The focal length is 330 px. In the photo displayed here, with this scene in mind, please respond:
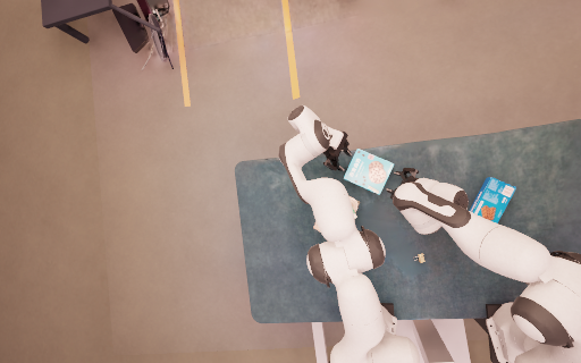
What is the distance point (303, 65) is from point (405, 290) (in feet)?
5.05

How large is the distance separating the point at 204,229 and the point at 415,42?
5.974 ft

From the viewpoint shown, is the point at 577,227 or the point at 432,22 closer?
the point at 577,227

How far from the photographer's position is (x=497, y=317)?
1.19 metres

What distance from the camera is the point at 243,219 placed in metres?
1.47

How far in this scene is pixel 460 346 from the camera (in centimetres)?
173.1

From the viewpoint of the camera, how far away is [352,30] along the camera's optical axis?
7.025 feet

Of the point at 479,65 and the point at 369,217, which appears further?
the point at 479,65

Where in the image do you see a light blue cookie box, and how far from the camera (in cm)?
(361,167), 131.8 cm

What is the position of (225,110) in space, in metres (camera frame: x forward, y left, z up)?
(2.307, 0.452, 0.492)

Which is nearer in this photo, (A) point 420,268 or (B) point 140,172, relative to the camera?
(A) point 420,268

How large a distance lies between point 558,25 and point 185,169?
7.997ft

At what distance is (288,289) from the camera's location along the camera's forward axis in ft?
4.61

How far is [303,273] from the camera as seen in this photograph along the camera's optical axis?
1395mm

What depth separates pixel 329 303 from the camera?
1.36 metres

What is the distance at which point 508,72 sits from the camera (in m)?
1.92

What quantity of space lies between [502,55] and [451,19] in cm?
36.3

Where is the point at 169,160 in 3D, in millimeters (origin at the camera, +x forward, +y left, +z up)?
(2380, 864, 150)
